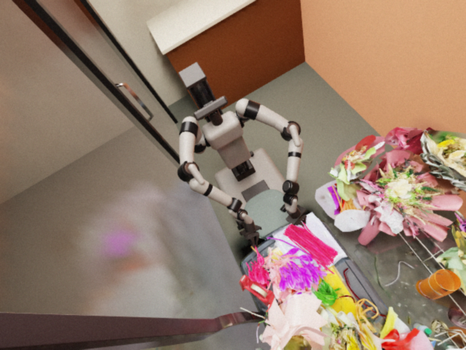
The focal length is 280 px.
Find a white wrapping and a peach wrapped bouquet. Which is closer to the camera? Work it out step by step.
White wrapping: pixel (350, 219), depth ≈ 176.5 cm
Peach wrapped bouquet: pixel (298, 321), depth ≈ 124.5 cm
Compare the depths: 124.5 < 176.5
Answer: peach wrapped bouquet
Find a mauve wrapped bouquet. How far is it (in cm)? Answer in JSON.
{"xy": [409, 183], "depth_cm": 148.5}
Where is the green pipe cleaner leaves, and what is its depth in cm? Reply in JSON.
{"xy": [328, 294], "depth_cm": 138.6}
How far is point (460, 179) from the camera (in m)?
1.251
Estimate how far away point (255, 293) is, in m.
1.450
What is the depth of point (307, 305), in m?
1.319
